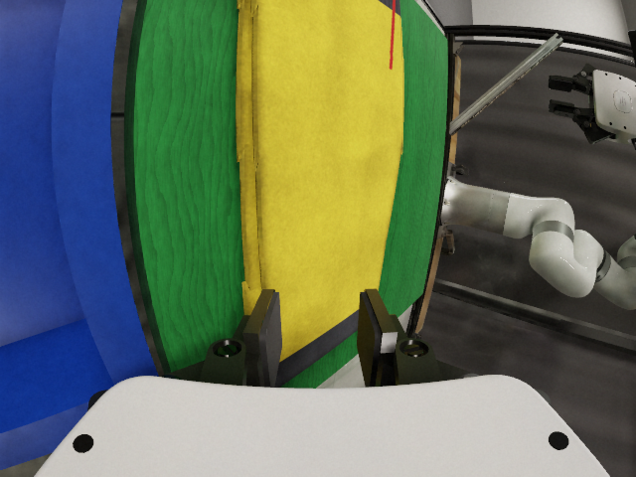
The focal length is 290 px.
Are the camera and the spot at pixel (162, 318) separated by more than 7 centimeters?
yes
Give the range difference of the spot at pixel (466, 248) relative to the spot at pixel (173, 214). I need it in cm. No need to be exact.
84 centimeters
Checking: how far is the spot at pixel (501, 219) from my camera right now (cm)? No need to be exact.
52 centimeters
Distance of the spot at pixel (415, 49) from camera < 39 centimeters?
yes
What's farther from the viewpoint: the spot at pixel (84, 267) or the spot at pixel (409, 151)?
the spot at pixel (409, 151)
